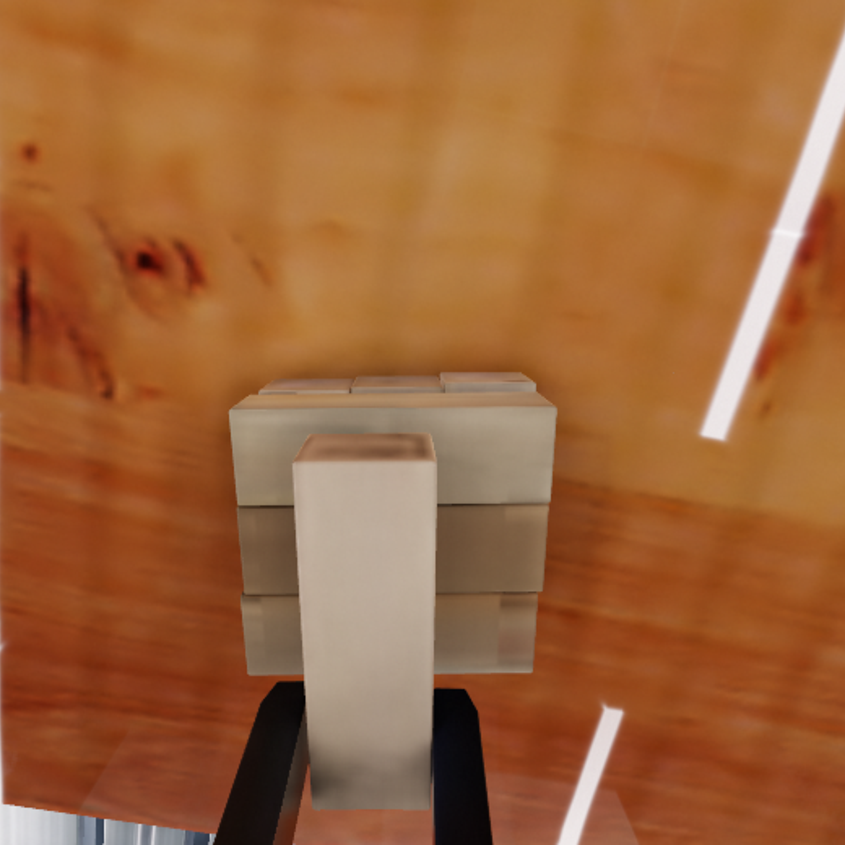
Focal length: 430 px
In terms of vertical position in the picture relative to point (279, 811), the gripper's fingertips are further up.
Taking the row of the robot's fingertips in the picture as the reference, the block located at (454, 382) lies above it.
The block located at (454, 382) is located 78 millimeters from the end effector's fingertips.
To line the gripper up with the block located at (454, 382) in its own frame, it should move 20 millimeters to the right and 68 millimeters up.
